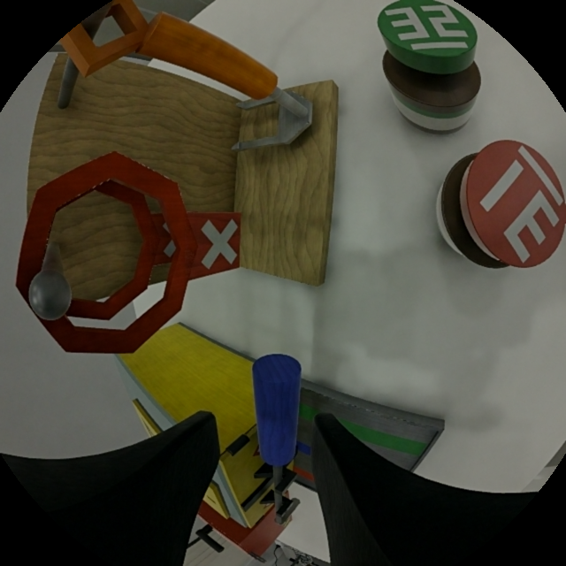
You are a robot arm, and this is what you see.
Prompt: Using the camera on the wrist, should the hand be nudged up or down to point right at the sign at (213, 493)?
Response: down

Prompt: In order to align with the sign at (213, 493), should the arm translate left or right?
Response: left

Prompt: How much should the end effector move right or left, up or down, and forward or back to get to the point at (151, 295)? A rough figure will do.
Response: left 18cm / up 5cm / forward 21cm

